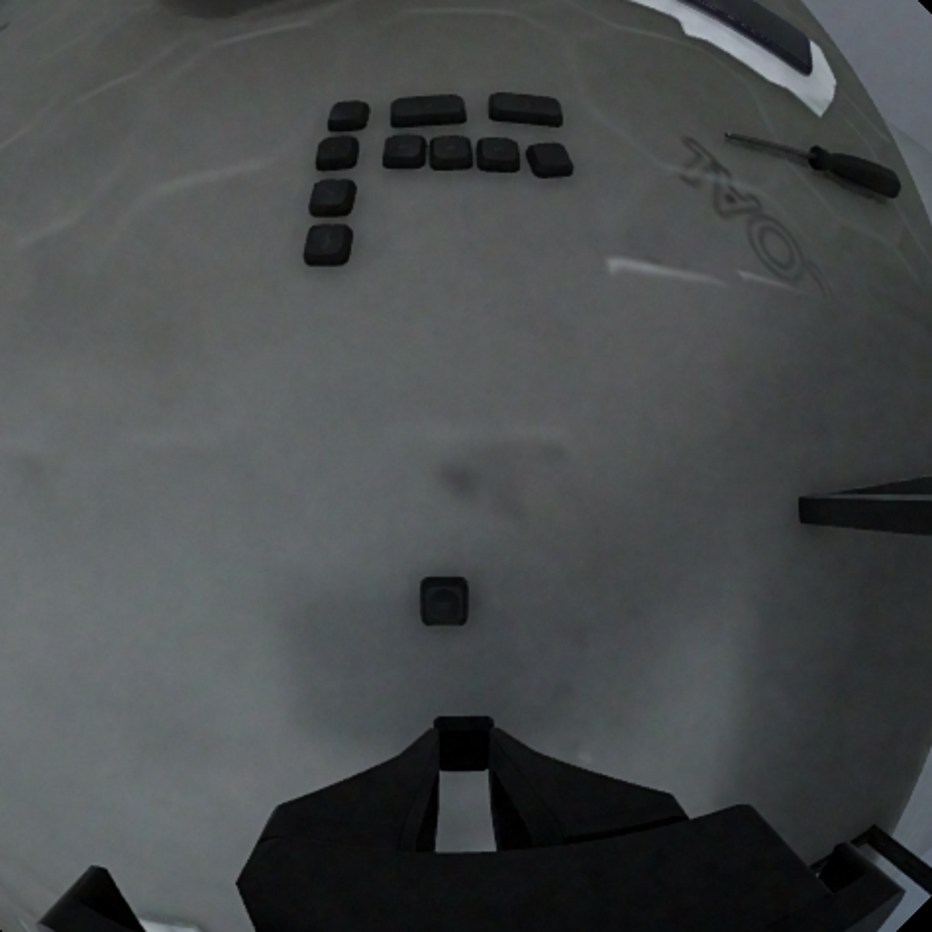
distance from fingertips to the wide keycap at 426,116 (millimetres):
242
the black screwdriver forward separation from the gripper tips along the approach axis (millimetres):
32
the black screwdriver vertical offset from gripper line, gripper frame (millimetres):
260 up
the black screwdriver left-right relation to gripper:
right
